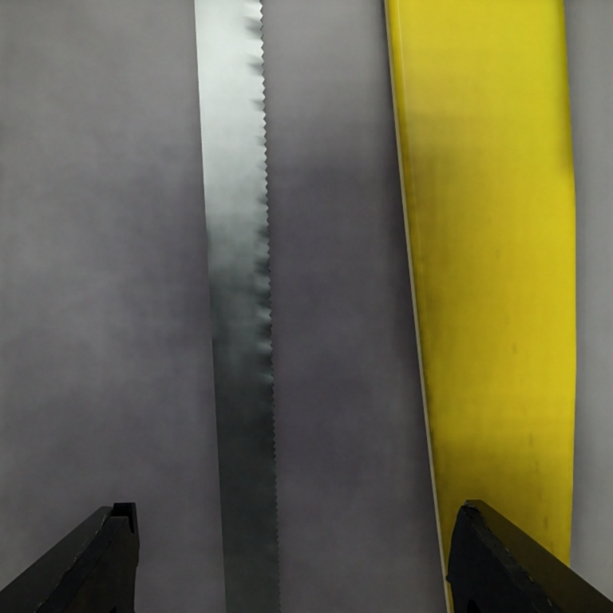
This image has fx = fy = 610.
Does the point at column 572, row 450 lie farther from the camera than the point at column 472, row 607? Yep.
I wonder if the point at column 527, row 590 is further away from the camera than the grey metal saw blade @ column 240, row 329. Nope.
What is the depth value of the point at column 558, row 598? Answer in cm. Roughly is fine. 6 centimeters.
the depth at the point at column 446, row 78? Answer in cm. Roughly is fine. 10 centimeters.
